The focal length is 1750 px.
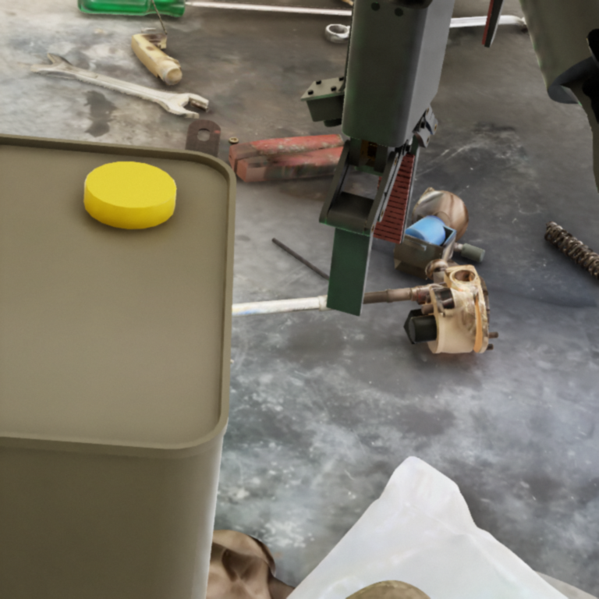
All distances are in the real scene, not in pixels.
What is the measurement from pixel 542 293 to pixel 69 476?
786mm

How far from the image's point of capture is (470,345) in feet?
4.328

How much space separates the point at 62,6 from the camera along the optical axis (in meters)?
1.765

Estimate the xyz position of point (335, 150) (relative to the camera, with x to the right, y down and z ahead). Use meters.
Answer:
(0.032, -0.132, 1.548)

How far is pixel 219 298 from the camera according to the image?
0.790m

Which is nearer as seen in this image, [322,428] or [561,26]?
[561,26]

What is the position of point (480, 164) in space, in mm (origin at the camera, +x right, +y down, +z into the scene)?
(165, -123, 1593)

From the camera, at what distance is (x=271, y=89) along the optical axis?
5.473 feet

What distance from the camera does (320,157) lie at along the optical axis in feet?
5.035

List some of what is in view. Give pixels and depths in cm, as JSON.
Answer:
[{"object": "brown mechanical component", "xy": [447, 330], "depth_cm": 131.0}, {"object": "long screwdriver", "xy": [177, 7], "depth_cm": 175.4}, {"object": "coil spring", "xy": [566, 241], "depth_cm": 147.0}, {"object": "silver open end spanner", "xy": [58, 66], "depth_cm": 164.6}]

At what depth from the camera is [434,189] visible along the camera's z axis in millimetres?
1493

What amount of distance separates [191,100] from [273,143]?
4.79 inches

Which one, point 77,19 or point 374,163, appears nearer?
point 374,163

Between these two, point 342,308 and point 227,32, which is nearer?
point 342,308

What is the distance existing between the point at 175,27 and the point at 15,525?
1100mm

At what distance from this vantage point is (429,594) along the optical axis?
3.555 feet

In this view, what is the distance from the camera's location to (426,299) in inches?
52.22

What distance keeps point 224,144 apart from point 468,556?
22.61 inches
